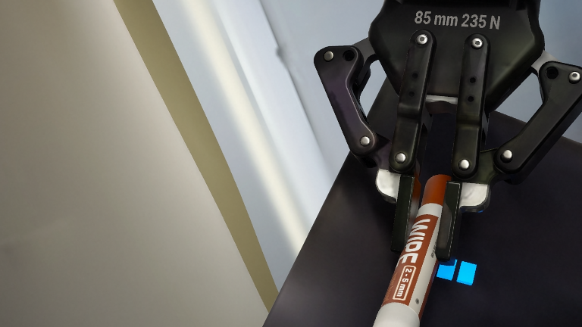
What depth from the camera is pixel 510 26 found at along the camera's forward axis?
0.416 meters

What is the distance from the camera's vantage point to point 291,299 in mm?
390

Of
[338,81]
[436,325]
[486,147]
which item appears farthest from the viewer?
[486,147]

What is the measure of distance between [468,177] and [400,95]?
0.163ft

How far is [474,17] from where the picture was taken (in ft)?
1.386

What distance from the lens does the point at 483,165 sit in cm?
40.7

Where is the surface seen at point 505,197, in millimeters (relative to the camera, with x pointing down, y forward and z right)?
(18, 481, 116)

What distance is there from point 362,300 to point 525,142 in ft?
0.334

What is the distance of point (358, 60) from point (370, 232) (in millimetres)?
84

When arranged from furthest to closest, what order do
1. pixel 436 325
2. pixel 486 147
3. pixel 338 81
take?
pixel 486 147 → pixel 338 81 → pixel 436 325

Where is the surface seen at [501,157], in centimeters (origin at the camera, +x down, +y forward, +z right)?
(-0.3, 40.5, 9.6)

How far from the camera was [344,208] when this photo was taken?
44.4cm

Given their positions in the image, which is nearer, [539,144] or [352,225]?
[539,144]

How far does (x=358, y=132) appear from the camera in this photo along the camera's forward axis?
1.383 ft

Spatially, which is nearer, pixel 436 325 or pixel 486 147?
pixel 436 325

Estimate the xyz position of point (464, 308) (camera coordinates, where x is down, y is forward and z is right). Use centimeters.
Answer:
(6.7, 41.0, 8.0)

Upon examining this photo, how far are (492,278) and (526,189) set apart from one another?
81mm

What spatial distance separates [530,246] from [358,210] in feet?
0.299

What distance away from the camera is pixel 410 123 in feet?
1.363

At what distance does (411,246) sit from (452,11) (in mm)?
115

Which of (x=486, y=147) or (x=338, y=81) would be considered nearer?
(x=338, y=81)

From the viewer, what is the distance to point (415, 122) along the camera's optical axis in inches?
16.34

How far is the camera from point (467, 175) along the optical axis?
0.403m
